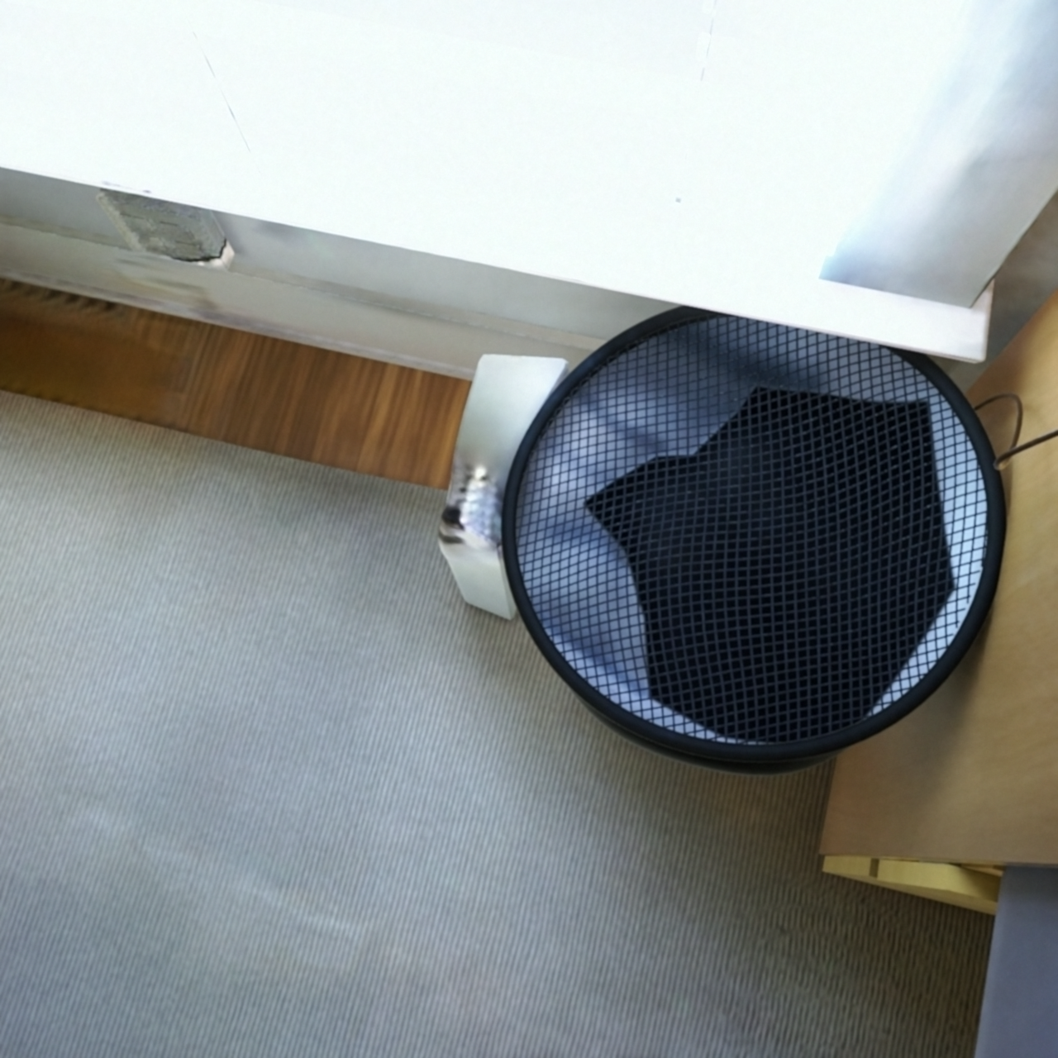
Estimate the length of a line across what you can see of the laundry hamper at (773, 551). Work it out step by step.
True size ≈ 40.8 cm
Opposite edges: (502, 497), (995, 597)
Size in the image = sqrt((995 - 502)^2 + (597 - 497)^2) = 503 px
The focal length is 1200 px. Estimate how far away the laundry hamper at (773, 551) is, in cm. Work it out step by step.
Distance from the camera = focal length * true size / size in the image = 1200 * 40.8 / 503 = 97.3 cm
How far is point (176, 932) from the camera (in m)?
1.339
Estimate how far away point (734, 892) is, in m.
1.329
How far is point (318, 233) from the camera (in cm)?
122.9
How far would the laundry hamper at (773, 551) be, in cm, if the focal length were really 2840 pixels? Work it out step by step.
Distance from the camera = focal length * true size / size in the image = 2840 * 40.8 / 503 = 230.4 cm
